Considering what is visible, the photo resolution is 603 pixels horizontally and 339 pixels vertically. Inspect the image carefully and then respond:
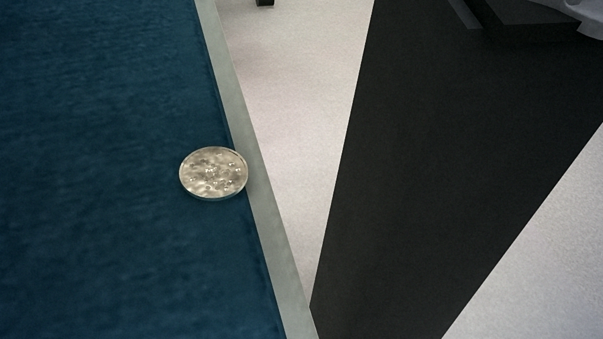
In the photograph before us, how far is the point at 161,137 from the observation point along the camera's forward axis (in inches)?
7.93

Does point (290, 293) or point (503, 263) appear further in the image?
point (503, 263)

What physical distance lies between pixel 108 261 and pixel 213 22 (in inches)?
5.90

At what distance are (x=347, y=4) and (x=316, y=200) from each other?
0.856 m

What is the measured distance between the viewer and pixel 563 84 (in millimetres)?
327

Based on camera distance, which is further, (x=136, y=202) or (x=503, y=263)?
(x=503, y=263)

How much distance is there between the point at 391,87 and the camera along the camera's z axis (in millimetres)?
395

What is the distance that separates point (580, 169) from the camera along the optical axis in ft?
4.164

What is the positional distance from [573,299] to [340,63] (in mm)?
861

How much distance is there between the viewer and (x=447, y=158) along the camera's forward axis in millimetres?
365

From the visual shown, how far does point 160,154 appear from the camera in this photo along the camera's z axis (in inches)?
7.69

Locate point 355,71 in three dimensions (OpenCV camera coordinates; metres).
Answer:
(0.159, -0.287, 1.457)

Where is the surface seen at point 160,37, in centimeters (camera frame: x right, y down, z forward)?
(-6.9, -6.5, 24.5)

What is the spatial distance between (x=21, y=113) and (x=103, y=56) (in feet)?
0.152

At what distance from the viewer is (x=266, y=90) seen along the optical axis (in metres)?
1.369

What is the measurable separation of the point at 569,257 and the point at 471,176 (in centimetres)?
85.6

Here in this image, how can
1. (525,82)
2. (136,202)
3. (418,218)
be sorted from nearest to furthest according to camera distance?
(136,202), (525,82), (418,218)

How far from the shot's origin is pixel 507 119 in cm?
34.4

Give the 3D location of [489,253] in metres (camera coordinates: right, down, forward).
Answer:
(0.188, 0.085, 0.500)

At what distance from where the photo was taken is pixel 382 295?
0.528 meters

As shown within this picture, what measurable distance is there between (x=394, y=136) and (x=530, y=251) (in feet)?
2.758

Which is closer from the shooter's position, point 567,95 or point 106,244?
point 106,244

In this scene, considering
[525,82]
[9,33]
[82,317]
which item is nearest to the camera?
[82,317]
